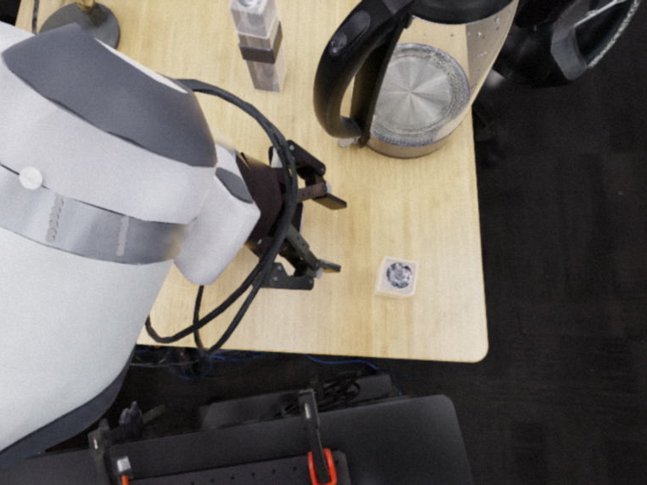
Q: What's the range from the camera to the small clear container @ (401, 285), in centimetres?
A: Roughly 42.6cm.
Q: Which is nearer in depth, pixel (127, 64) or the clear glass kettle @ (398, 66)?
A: Pixel (127, 64).
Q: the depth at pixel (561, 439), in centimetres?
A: Roughly 119.0cm.
